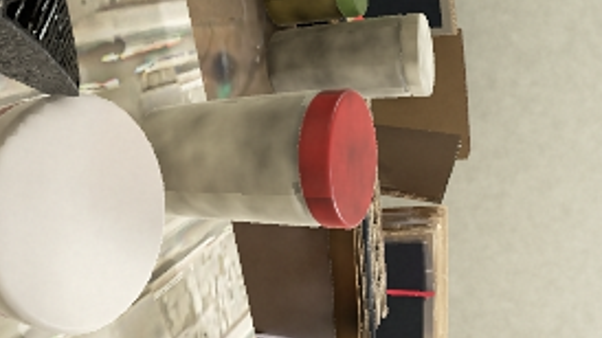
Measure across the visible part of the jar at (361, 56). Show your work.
True size ≈ 21.0 cm
Endpoints: (266, 61), (432, 54)
Size in pixels = √((432 − 266)² + (61 − 54)²) = 166 px
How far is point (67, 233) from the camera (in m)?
0.181
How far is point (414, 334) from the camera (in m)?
1.664
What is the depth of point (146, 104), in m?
0.409
